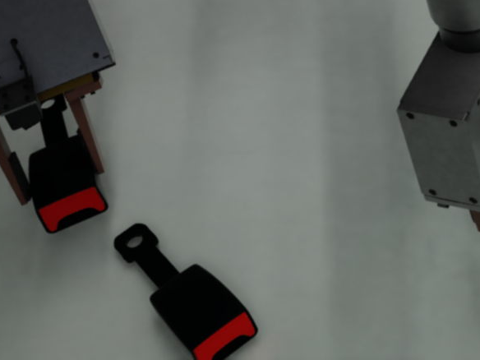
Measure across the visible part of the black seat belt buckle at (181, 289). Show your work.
True size ≈ 4.7 cm
Opposite edges: (154, 310), (207, 270)
Apparent size = √((207 − 154)² + (310 − 270)²) = 66 px
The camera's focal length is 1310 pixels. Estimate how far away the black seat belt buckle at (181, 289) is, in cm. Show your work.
Depth = focal length × true size ÷ apparent size = 1310 × 4.7 ÷ 66 = 93.3 cm
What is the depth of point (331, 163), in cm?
102.9
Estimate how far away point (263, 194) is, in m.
1.023
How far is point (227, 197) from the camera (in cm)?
103.0
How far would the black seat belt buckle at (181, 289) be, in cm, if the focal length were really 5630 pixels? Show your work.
Depth = focal length × true size ÷ apparent size = 5630 × 4.7 ÷ 66 = 400.9 cm
